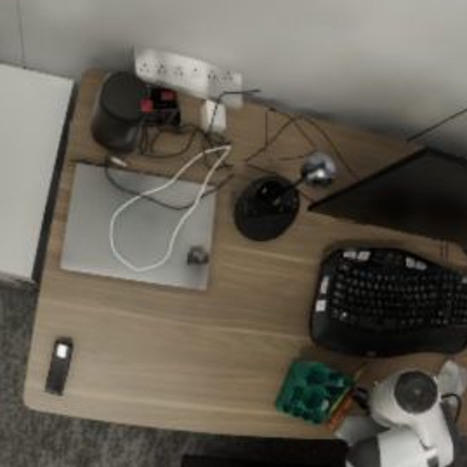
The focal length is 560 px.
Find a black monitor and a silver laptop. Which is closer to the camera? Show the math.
Black monitor: pixel (459, 184), depth: about 84.1 cm
Silver laptop: pixel (139, 219), depth: about 115.1 cm
Depths: 84.1 < 115.1
Answer: black monitor
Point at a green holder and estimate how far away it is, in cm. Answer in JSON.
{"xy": [299, 393], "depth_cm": 109.8}
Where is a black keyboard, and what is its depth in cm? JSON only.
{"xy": [374, 287], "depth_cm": 118.2}
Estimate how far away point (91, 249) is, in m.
1.117
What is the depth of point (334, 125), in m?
1.318
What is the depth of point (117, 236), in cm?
113.3
